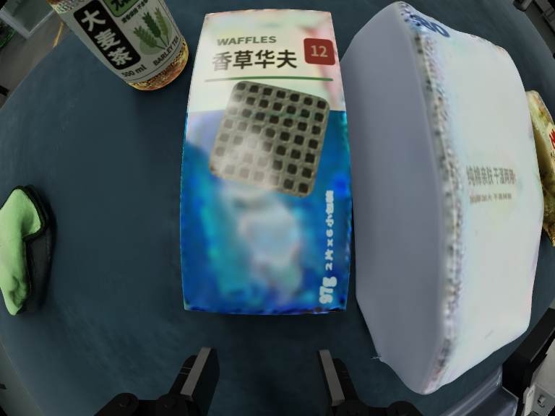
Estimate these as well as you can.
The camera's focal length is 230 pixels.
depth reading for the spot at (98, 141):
17.8cm.
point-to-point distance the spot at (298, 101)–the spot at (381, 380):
24.8cm.
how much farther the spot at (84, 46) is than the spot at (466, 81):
10.8cm.
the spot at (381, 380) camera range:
16.8cm.
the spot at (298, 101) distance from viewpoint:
12.8cm.
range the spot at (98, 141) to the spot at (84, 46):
17.5cm.
